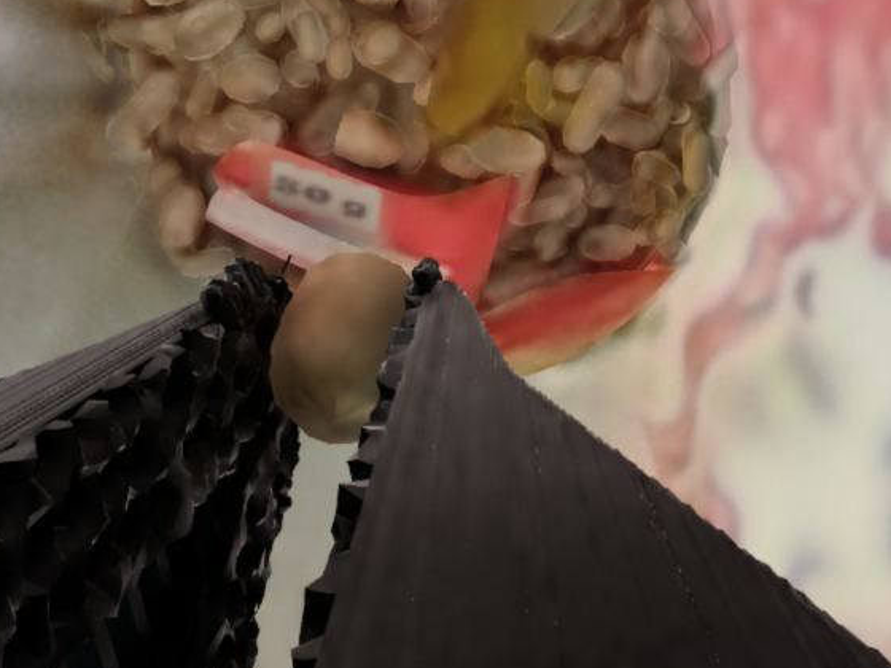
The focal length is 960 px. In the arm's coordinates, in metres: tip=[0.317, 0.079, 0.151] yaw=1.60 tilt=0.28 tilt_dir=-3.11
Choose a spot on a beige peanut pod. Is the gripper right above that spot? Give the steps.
Beige peanut pod: pixel (381, 132)
Where the gripper would land: (455, 136)
Error right in the image ~ -0.020 m
Error up in the image ~ 0.001 m
Image right, in the arm's axes = (cos(yaw), sin(yaw)) = (cos(1.60), sin(1.60)) = (-0.029, 1.000)
Image up, in the arm's axes = (-sin(yaw), cos(yaw)) = (-1.000, -0.029)
Move = error right * image right + error up * image up = -0.020 * (-0.029, 1.000) + 0.001 * (-1.000, -0.029) = (0.000, -0.020) m
Target = tip + move = (0.317, 0.079) + (0.000, -0.020) = (0.317, 0.059) m
Distance to move = sqrt(0.000**2 + (-0.020)**2) = 0.02000 m
Lined up (within 0.02 m)? 0.02000 >= 0.02, so no
